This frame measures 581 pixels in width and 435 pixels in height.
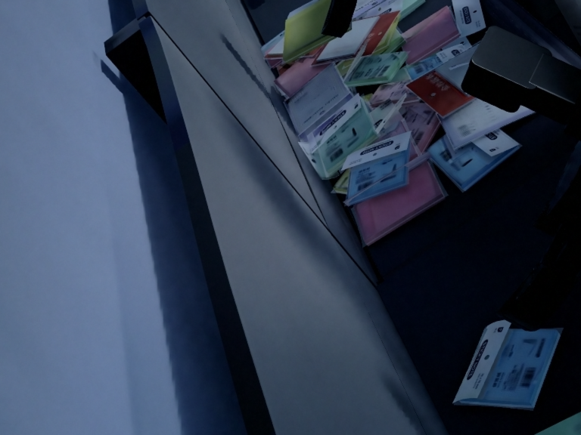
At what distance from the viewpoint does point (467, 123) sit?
1.231 m

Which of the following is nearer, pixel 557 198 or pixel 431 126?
pixel 557 198

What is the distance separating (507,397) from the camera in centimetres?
92.9

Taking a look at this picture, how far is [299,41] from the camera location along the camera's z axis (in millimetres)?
1384

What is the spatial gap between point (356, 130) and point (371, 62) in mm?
155

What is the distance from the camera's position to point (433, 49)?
1391mm

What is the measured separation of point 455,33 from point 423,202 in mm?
297

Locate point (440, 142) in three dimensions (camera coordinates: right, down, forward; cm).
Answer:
(17.5, -8.8, 125.2)

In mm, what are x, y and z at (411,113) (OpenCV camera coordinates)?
(148, -128, 1317)

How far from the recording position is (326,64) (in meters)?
1.526

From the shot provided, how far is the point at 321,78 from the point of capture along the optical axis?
150.1 centimetres

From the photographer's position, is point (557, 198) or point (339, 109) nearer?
point (557, 198)

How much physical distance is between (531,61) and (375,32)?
77.8 centimetres

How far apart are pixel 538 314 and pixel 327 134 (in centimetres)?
61.2

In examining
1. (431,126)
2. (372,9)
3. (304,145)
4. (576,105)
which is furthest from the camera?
(372,9)

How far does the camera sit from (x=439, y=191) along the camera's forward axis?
1188 mm

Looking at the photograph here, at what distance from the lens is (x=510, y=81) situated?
0.708 metres
